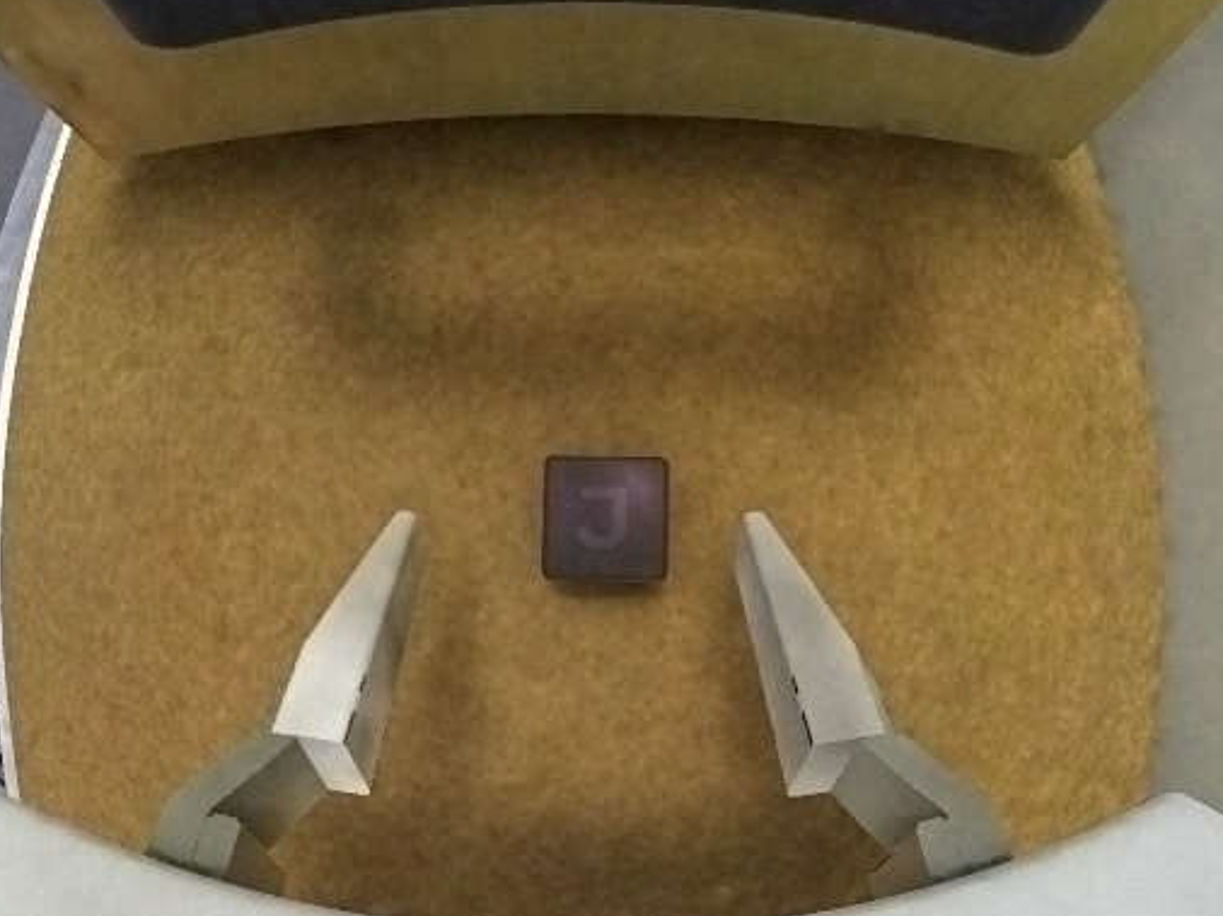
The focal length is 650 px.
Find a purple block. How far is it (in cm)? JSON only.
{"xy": [627, 494], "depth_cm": 15.8}
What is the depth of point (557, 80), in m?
0.193
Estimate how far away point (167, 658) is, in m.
0.175
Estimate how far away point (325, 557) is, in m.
0.185
